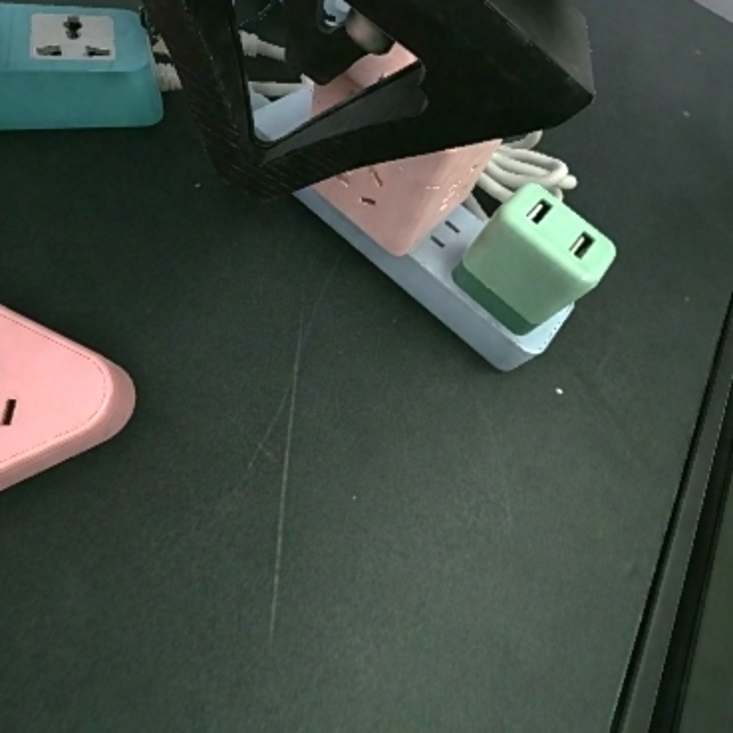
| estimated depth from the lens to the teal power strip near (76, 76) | 6.9 inches |
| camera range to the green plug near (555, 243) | 5.3 inches |
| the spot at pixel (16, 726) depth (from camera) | 5.2 inches |
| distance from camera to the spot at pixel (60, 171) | 7.4 inches |
